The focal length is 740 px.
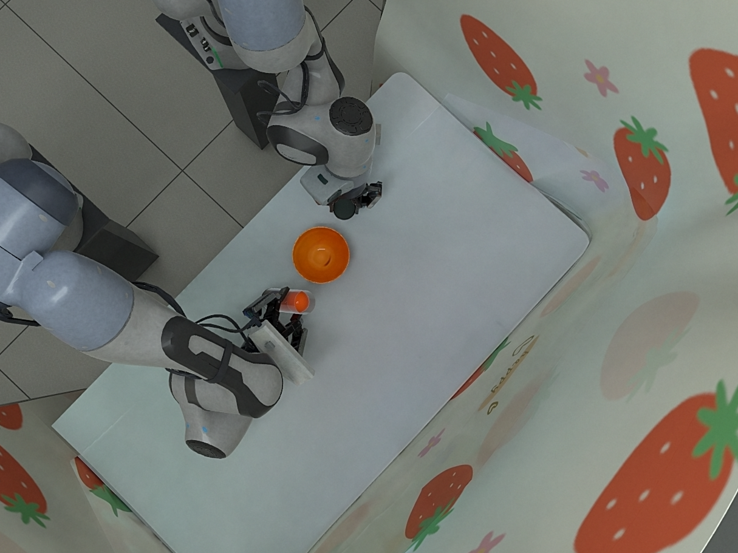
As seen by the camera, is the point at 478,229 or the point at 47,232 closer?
the point at 47,232

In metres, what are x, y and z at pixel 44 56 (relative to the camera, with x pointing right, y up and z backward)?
(-1.003, 0.679, -2.287)

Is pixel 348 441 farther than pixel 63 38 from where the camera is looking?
No

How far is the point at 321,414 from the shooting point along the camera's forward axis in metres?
1.52

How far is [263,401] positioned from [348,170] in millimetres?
412

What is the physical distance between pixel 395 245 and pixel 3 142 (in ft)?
2.48

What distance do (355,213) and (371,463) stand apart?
50.9cm

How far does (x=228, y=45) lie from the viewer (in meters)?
1.45

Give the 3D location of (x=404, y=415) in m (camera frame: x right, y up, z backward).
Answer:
(0.074, -0.286, -1.524)

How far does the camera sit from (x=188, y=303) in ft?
5.00

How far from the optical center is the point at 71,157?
2.26 metres

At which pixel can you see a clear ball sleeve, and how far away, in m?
(285,304), 1.389 m

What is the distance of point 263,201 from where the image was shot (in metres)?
2.28

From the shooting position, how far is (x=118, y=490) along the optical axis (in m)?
1.49

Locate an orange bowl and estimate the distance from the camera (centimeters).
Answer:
[317, 254], 154.0 centimeters

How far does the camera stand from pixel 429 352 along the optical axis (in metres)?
1.54

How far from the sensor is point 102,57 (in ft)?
7.53

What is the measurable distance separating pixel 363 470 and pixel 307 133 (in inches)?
27.89

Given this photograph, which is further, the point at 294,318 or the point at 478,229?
the point at 478,229
